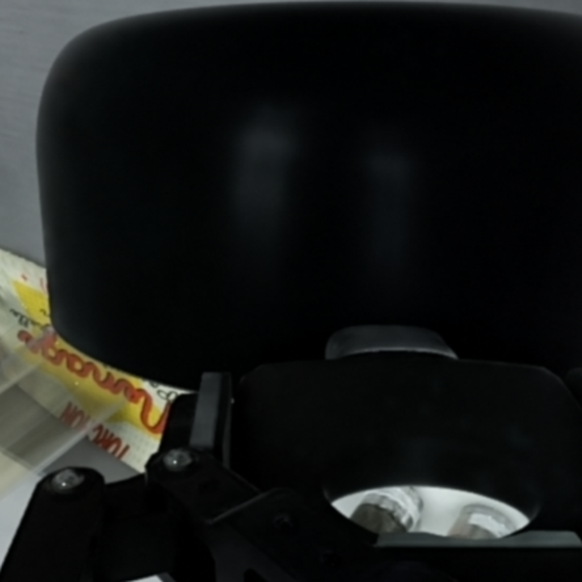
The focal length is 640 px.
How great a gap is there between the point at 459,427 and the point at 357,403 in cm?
2.2

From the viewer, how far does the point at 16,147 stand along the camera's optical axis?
0.630 meters

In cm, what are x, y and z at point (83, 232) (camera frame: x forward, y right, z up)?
(19.8, -6.4, 1.8)

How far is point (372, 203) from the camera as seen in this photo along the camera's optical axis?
0.163m

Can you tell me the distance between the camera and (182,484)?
0.342 ft

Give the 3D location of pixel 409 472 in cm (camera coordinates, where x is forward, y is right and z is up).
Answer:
(13.4, 2.5, -3.8)

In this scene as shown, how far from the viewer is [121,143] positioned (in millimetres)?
180

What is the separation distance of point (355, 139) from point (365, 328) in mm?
46

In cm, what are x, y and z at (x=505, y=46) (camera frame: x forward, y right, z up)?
(16.8, 5.1, 5.8)

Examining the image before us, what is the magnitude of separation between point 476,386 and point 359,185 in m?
0.056

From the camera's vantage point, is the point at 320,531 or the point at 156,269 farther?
the point at 156,269

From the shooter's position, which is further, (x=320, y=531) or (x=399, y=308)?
(x=399, y=308)

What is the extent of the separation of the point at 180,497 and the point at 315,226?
0.278 ft

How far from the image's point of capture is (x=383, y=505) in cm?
54.1

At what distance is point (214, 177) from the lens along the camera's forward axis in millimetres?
168

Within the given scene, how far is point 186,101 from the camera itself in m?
0.169

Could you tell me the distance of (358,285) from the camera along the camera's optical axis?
0.551 ft

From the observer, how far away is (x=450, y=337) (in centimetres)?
17.4

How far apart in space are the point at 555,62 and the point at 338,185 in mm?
62
